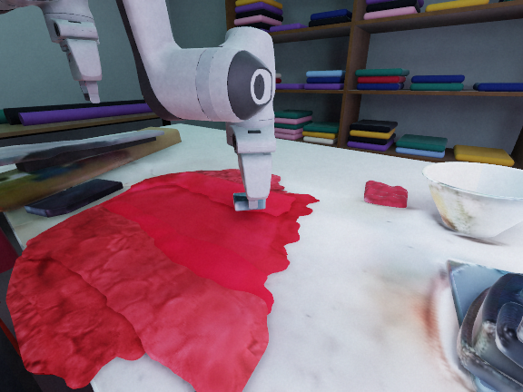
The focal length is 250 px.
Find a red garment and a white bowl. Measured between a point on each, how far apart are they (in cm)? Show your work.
Red garment: pixel (99, 286), depth ≈ 34.8 cm
White bowl: pixel (471, 198), depth ≈ 41.2 cm
Gap across the image ≈ 58.5 cm
Depth gap = 41.2 - 34.8 = 6.4 cm
Straight-line distance = sqrt(gap across the image^2 + depth gap^2) = sqrt(58.5^2 + 6.4^2) = 58.8 cm
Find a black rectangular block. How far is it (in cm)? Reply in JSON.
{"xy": [78, 197], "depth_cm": 59.6}
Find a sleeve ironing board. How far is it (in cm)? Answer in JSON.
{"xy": [4, 156], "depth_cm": 54.6}
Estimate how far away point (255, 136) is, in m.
0.393
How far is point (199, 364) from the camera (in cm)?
24.9
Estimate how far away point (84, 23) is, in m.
0.510
